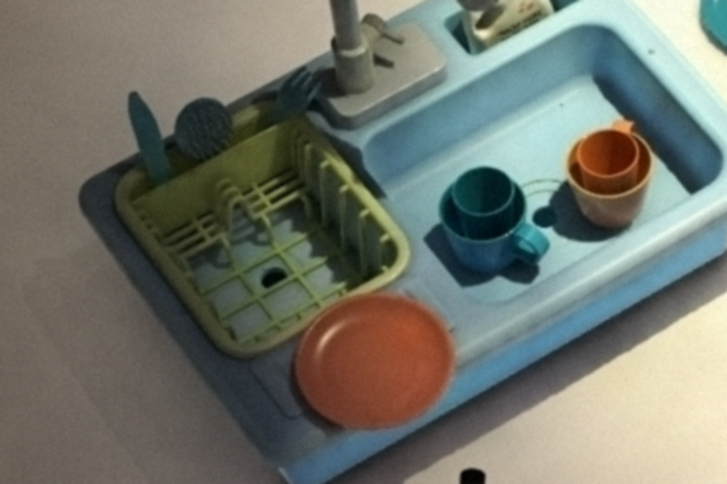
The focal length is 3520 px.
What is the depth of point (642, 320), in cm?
234.9
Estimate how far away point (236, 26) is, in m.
2.532
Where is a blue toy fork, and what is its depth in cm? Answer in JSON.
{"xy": [292, 95], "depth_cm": 234.0}
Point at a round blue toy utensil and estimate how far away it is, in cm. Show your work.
Pixel: (200, 121)
Opposite edges: (182, 151), (226, 107)
Span in pixels = sqrt((226 - 182)^2 + (151 - 107)^2) = 62 px
Actual span: about 4.1 cm
Depth = focal length * actual span / span in pixels = 3520 * 4.1 / 62 = 232.8 cm
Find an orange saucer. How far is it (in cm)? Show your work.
Pixel: (368, 351)
Opposite edges: (294, 361), (454, 361)
Span in pixels = 454 - 294 = 160 px
Actual span: about 10.0 cm
Depth = focal length * actual span / span in pixels = 3520 * 10.0 / 160 = 220.0 cm
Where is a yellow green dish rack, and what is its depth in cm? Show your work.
Pixel: (235, 163)
Opposite edges: (175, 290), (346, 163)
Span in pixels = sqrt((346 - 175)^2 + (290 - 163)^2) = 213 px
Actual span: about 14.3 cm
Depth = focal length * actual span / span in pixels = 3520 * 14.3 / 213 = 236.3 cm
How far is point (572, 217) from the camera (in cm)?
236.2
